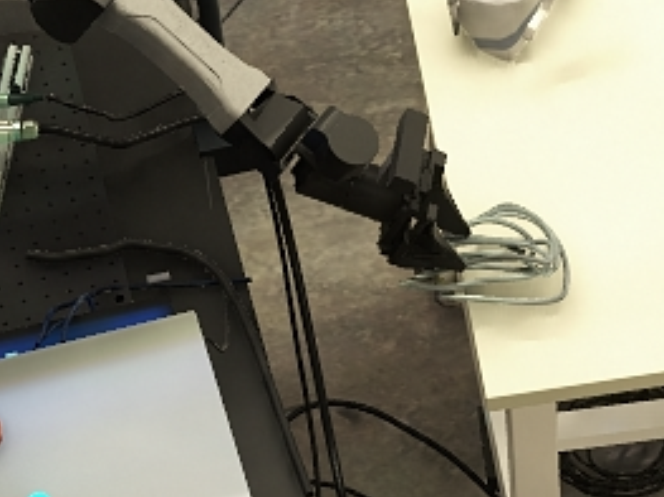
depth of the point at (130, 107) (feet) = 13.4
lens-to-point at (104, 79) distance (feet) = 13.5
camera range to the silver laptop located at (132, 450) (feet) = 11.8
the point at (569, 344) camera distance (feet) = 12.5
